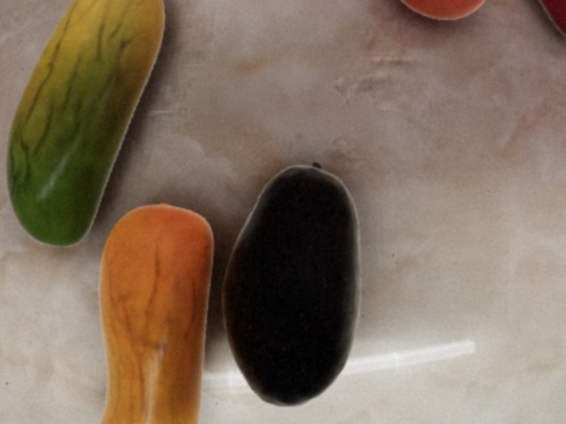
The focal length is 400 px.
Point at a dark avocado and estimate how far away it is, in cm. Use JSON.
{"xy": [288, 358], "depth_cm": 12.5}
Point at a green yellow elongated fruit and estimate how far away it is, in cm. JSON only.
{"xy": [81, 106], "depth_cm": 12.5}
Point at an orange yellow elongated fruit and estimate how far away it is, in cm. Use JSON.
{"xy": [173, 288], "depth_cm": 12.9}
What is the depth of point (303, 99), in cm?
16.2
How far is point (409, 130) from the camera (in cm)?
16.4
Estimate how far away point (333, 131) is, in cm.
16.3
